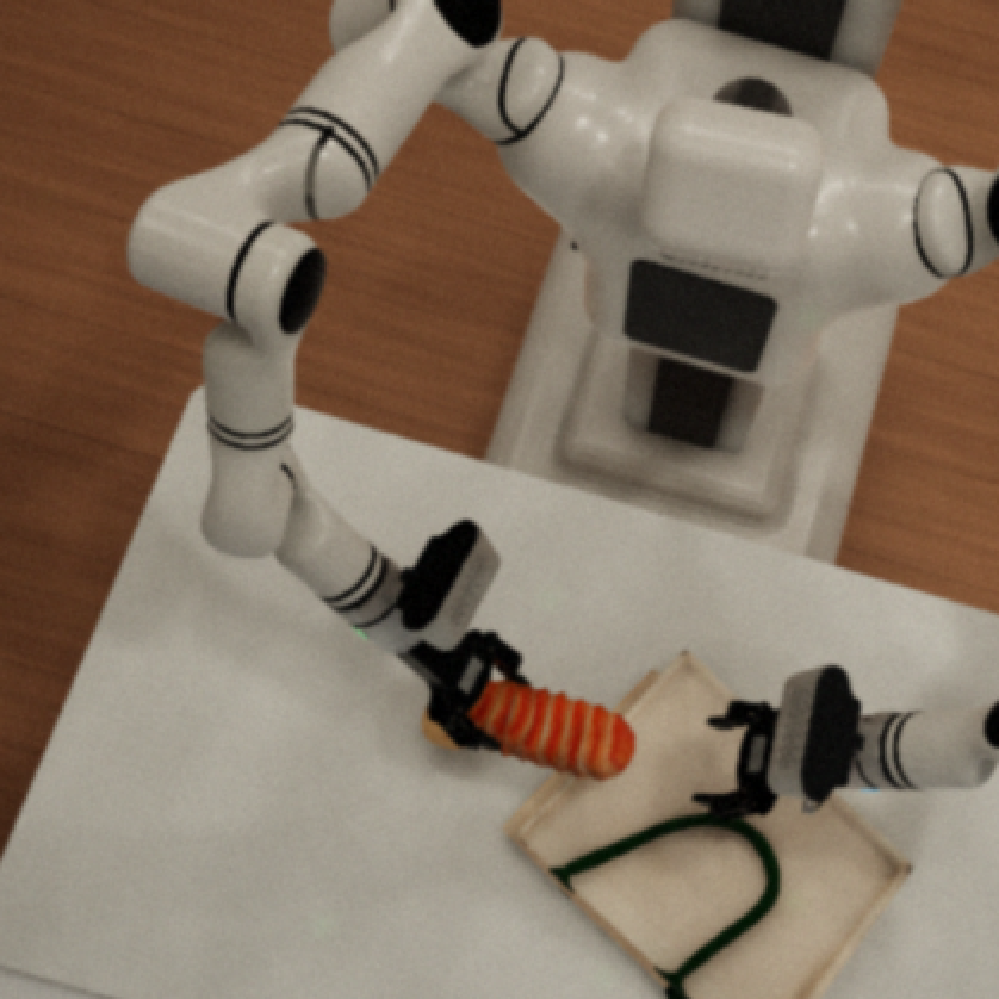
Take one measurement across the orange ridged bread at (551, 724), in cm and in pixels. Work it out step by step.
Real size ≈ 6.9 cm
Edges: (539, 767), (562, 691)
Size in pixels = √((562 − 539)² + (767 − 691)²) = 79 px
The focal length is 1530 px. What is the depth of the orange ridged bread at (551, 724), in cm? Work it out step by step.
Distance = focal length × real size ÷ size in pixels = 1530 × 6.9 ÷ 79 = 133.6 cm
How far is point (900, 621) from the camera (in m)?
1.581
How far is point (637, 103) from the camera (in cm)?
113.9
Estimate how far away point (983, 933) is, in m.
1.506
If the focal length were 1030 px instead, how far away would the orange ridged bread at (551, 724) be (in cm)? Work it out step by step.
Distance = focal length × real size ÷ size in pixels = 1030 × 6.9 ÷ 79 = 90.0 cm
